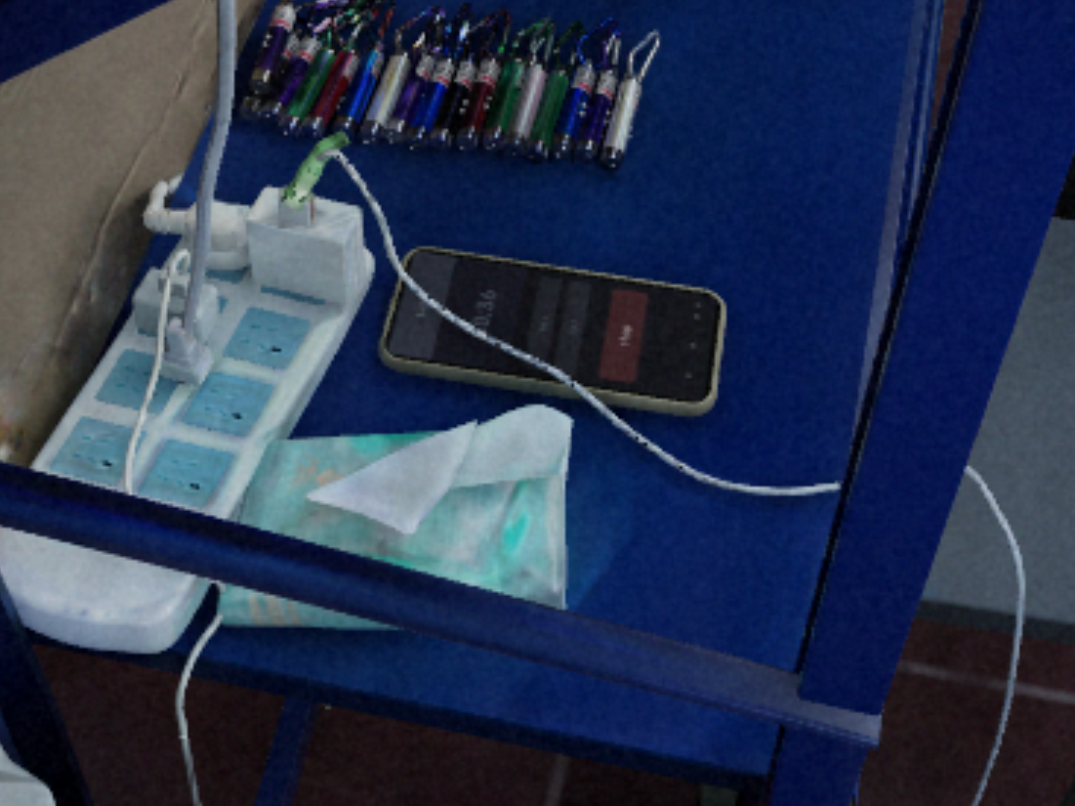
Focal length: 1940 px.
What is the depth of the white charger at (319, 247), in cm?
93.8
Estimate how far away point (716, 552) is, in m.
0.933
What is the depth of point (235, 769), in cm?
176.6
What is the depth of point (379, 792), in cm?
176.6
